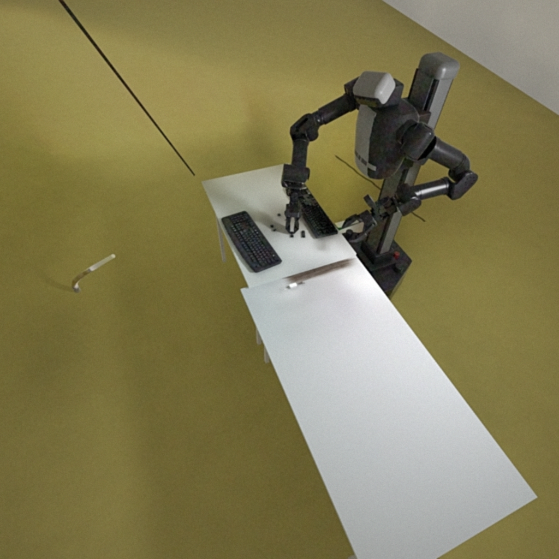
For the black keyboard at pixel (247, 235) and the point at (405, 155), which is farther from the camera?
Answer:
black keyboard at pixel (247, 235)
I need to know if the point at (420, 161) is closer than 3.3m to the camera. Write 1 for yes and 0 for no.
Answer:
1
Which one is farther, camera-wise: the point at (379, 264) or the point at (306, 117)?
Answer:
point at (379, 264)
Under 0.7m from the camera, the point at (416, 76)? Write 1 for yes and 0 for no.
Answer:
0
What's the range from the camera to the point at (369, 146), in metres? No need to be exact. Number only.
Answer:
1.6
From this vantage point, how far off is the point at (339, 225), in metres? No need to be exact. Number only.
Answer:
3.0
